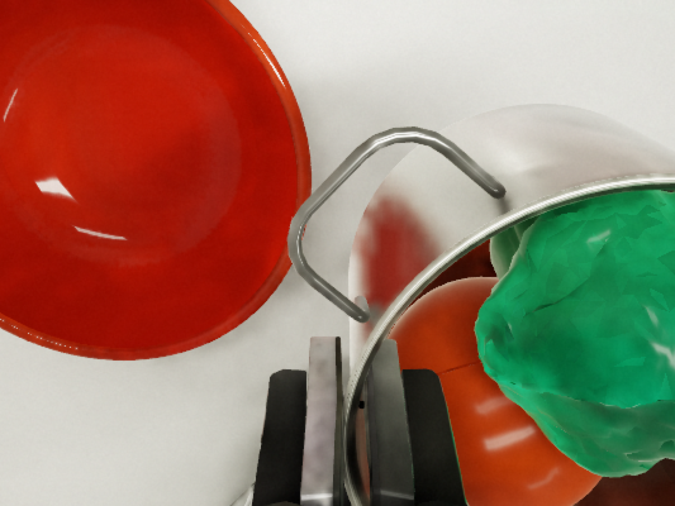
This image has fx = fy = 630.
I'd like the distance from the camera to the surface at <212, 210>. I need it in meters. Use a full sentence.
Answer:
From the lens, the surface at <212, 210> is about 0.286 meters away.
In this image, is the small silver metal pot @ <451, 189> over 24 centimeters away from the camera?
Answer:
no
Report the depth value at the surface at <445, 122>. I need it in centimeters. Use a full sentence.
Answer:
The camera sees the surface at <445, 122> at a depth of 27.6 centimeters.
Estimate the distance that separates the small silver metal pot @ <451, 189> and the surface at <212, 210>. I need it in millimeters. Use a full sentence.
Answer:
The 3D distance between the small silver metal pot @ <451, 189> and the surface at <212, 210> comes to 188 millimeters.
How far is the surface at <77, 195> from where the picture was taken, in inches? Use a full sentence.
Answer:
The range from the camera to the surface at <77, 195> is 11.3 inches.
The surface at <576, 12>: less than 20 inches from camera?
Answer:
yes
